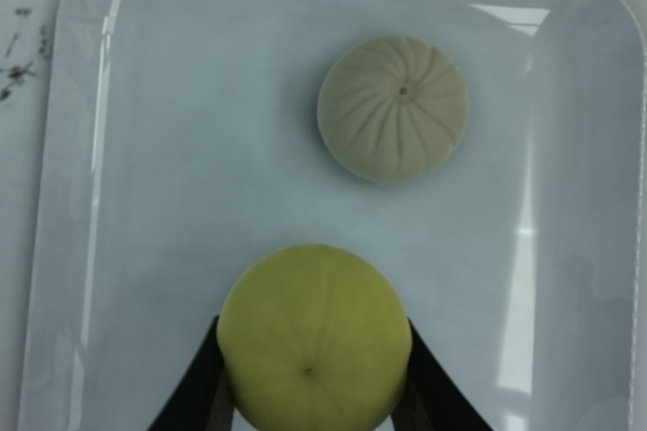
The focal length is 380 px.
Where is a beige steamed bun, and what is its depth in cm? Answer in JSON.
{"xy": [376, 117], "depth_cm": 12.4}
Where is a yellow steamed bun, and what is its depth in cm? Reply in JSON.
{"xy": [291, 371], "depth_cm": 8.8}
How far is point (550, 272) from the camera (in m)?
0.160
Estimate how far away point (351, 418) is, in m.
0.088
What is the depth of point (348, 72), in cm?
13.0
